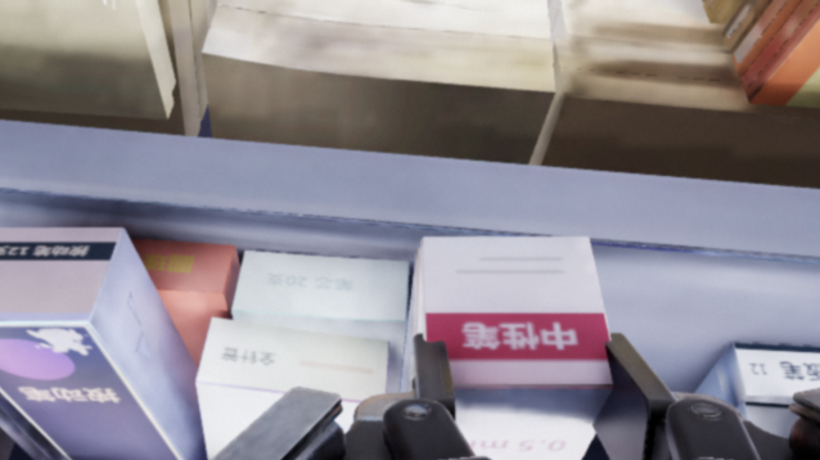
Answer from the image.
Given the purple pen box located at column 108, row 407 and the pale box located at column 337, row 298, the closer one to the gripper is the pale box.
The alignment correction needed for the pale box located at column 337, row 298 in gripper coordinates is 5.0 cm left and 1.7 cm down.
